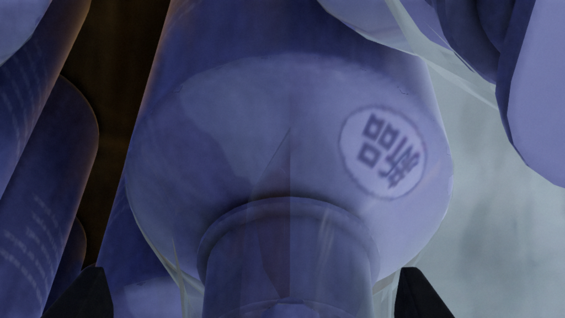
Tell me the sideways distance I'd have to cover to line up with point 100,223. In millimeters, please.
Answer:
My estimate is 98 mm to the left.
Tell me the sideways distance I'd have to cover to line up with point 8,80. In millimeters, please.
Answer:
My estimate is 75 mm to the left.
Tell me the sideways distance I'd have to cover to line up with point 129,102. In millimeters, please.
Answer:
My estimate is 69 mm to the left.
What's the remaining forward stroke to point 129,102? In millimeters, please.
Answer:
Around 185 mm to go.
distance camera point 100,223
In millimeters, please.
Answer:
Looks like 387 mm.
Project the fingertip-to-point 8,80 vector onto the approach axis: how long is it? In millimeters, please.
Answer:
Approx. 83 mm.
